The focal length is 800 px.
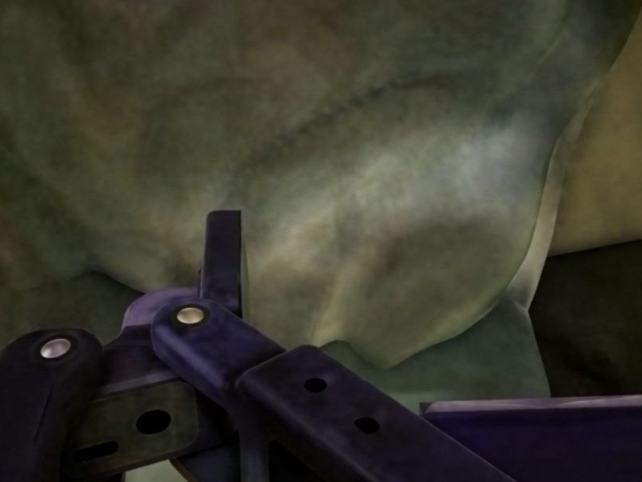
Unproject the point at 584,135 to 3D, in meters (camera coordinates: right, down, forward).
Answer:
(0.102, -0.041, 0.312)

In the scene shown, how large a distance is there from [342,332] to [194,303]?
13.4 cm

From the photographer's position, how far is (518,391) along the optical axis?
27.9 centimetres

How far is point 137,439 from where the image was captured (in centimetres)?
11.4

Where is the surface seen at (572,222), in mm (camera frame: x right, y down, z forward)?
(105, -8, 335)

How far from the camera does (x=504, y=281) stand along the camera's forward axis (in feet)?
0.79

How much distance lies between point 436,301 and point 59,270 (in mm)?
117

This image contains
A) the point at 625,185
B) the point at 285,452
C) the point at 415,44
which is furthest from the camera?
the point at 625,185

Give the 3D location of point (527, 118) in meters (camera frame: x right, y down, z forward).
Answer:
(0.058, -0.034, 0.226)

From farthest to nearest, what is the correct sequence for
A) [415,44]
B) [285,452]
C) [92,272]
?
1. [92,272]
2. [415,44]
3. [285,452]

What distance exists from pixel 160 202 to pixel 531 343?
136mm

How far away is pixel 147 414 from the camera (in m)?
0.11

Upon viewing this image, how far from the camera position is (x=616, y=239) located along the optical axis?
0.34 metres

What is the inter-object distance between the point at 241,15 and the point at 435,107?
0.06 metres

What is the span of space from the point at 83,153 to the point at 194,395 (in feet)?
0.48

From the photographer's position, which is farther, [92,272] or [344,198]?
[92,272]

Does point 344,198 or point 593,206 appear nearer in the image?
point 344,198

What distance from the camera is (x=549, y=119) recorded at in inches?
9.13

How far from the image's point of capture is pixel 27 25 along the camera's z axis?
0.23 meters

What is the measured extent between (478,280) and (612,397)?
5.19 inches

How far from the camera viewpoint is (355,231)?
0.748 ft

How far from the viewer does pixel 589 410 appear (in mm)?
98

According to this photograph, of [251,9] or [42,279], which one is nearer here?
[251,9]
